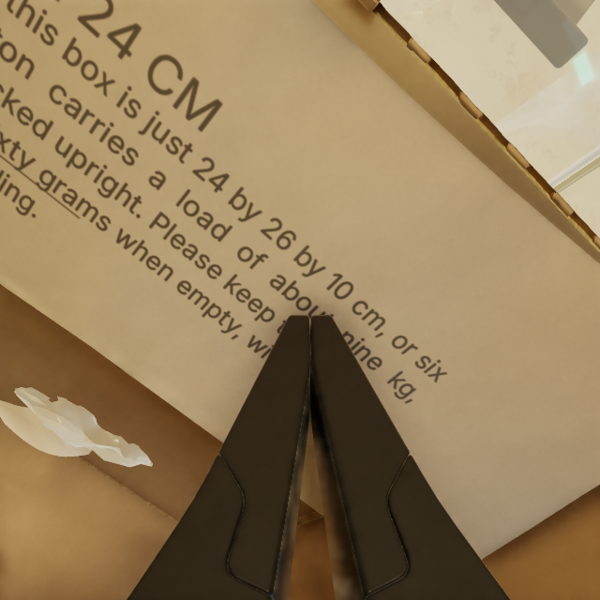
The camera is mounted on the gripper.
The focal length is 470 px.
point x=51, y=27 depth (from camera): 8.2 centimeters
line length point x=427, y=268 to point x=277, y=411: 4.4 centimeters
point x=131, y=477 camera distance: 22.3 centimeters
